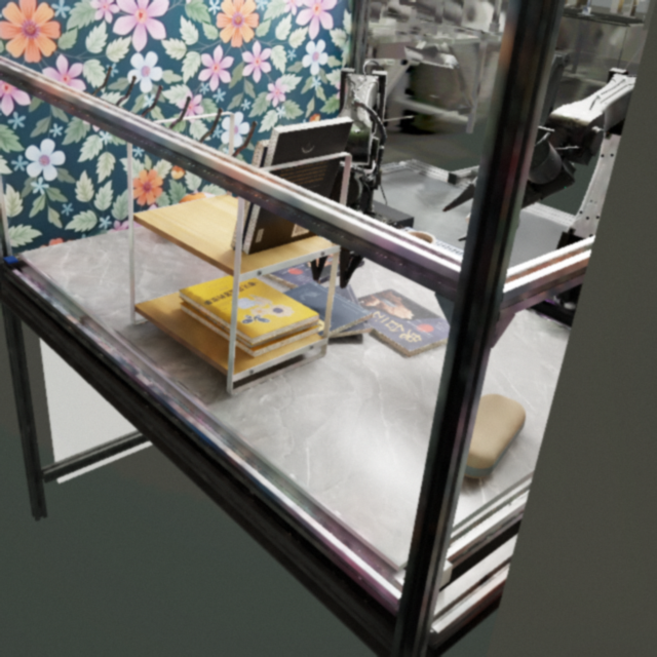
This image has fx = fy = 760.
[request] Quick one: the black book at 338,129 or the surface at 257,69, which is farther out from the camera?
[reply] surface at 257,69
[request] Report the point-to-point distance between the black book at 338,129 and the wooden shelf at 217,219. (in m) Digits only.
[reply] 0.29
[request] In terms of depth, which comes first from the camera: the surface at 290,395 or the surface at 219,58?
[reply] surface at 290,395
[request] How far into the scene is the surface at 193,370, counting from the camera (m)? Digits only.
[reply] 1.25
